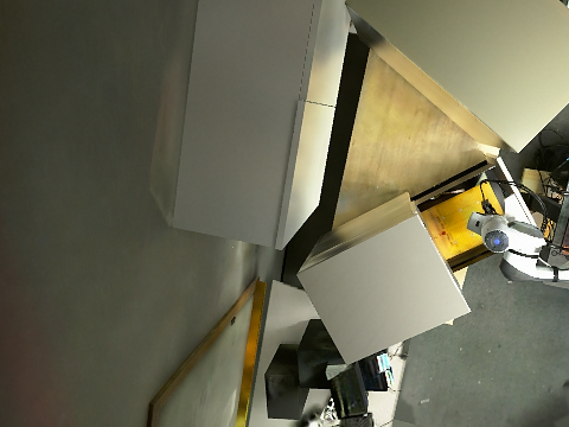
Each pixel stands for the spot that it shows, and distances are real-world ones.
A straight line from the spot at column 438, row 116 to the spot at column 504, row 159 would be 1.0 meters long.
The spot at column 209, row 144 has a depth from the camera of 1.4 meters.
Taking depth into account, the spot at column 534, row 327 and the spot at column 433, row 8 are 2.4 meters apart.
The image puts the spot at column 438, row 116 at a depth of 2.4 meters.
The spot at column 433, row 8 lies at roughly 1.6 meters from the camera.
